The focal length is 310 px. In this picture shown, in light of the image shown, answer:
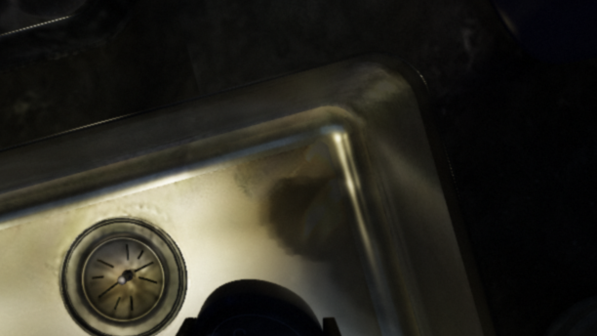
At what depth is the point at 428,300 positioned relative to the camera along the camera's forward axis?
0.26 meters

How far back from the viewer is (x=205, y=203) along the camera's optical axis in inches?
11.77

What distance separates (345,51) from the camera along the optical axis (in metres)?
0.16

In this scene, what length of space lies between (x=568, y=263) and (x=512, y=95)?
3.61 inches

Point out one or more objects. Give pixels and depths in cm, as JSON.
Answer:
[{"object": "sink strainer", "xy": [126, 273], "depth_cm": 30.1}]

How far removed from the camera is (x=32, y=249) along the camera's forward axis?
0.924 ft

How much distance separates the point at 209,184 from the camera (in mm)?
298

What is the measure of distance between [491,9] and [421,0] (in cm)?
3.6

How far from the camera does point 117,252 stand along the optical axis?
0.30m

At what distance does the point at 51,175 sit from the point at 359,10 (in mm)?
277

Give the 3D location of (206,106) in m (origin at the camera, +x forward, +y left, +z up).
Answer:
(0.180, 0.055, 0.036)

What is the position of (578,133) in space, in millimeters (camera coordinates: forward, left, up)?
(174, -145, 18)

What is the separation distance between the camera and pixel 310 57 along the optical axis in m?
0.16

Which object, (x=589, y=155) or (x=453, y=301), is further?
(x=453, y=301)

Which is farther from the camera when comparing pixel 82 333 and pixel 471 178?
pixel 82 333

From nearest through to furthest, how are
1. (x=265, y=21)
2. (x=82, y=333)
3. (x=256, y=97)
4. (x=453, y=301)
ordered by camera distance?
1. (x=265, y=21)
2. (x=256, y=97)
3. (x=453, y=301)
4. (x=82, y=333)

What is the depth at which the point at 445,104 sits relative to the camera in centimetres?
16.7

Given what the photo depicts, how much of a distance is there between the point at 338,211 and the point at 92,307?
261mm
